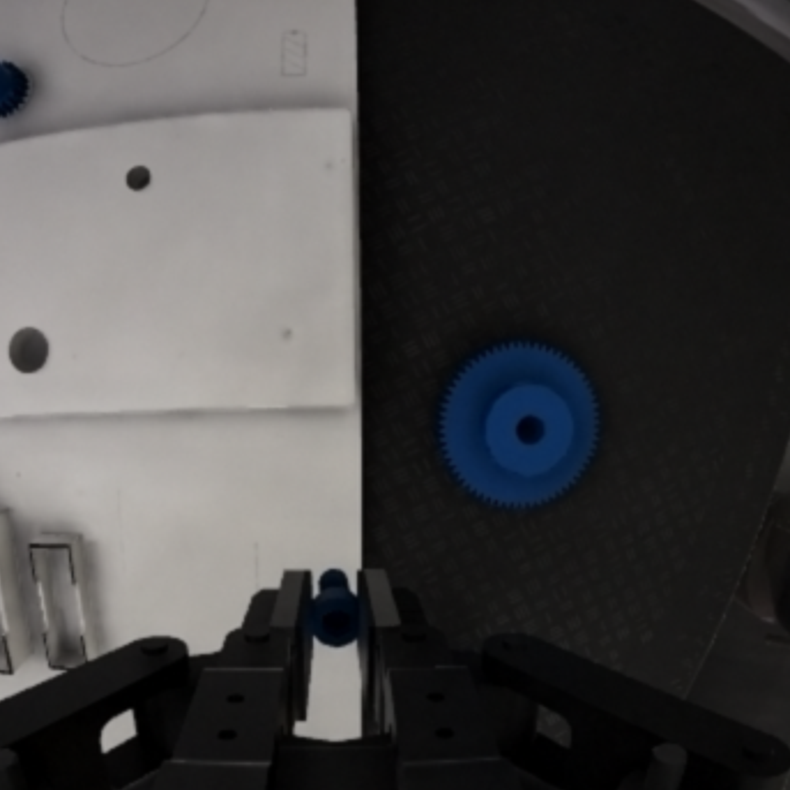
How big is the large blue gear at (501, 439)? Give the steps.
Physical span ≈ 6.1 cm
Edges: (460, 481), (575, 366)
Apparent span = sqrt((575 - 460)^2 + (481 - 366)^2) = 163 px
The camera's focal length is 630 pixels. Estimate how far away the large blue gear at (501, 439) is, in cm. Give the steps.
Distance from the camera = focal length * physical span / apparent span = 630 * 6.1 / 163 = 23.6 cm
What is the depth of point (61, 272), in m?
0.20
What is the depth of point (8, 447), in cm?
22.9
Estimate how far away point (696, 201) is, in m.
0.22
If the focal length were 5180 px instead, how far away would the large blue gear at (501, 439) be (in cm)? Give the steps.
Distance from the camera = focal length * physical span / apparent span = 5180 * 6.1 / 163 = 193.9 cm
